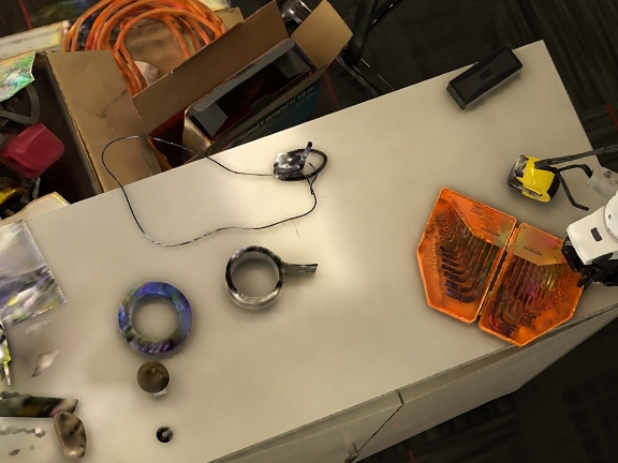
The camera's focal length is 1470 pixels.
* **farthest of the orange case near (446, 247) and the point at (526, 366):** The point at (526, 366).
* **est. distance the point at (472, 285) to the orange case near (446, 247):** 0.07 m.
* **the dark angular slab near (35, 409) ↔ the black box near (498, 69) distance:** 0.92 m.
* **the black box near (498, 69) range from camera:** 2.41 m.
* **point-to-point distance the point at (181, 324)–the point at (13, 310):** 0.26 m.
* **shallower of the dark angular slab near (35, 409) and the point at (560, 344):** The dark angular slab near (35, 409).
